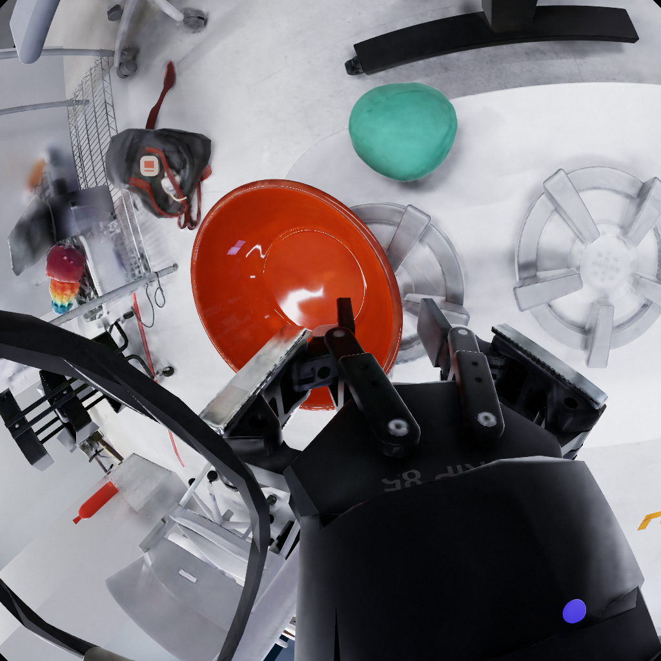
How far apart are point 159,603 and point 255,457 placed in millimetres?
943

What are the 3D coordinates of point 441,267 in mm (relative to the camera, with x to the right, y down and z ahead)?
(76, -43, 208)

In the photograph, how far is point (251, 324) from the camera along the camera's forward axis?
0.849 feet

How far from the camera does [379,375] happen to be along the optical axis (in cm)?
9.7

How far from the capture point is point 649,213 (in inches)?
4.49

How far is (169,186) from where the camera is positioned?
2.481 ft

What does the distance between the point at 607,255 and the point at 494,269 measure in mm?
84

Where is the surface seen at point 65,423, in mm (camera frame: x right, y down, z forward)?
(-1305, 460, 1140)

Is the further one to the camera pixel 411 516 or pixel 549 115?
pixel 549 115

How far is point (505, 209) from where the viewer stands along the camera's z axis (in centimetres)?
18.0

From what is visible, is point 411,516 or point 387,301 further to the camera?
point 387,301

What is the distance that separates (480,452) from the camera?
0.075 m

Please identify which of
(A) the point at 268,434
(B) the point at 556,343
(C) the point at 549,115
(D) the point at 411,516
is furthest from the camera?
(B) the point at 556,343

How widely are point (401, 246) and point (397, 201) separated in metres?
0.039

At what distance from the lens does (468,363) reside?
0.333 feet

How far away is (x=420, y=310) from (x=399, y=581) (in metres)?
0.149

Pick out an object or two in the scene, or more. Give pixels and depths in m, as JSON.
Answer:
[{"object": "office chair", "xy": [213, 505], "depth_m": 1.557}, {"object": "backpack", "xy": [173, 155], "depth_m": 0.700}]

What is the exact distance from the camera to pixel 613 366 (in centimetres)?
18.2
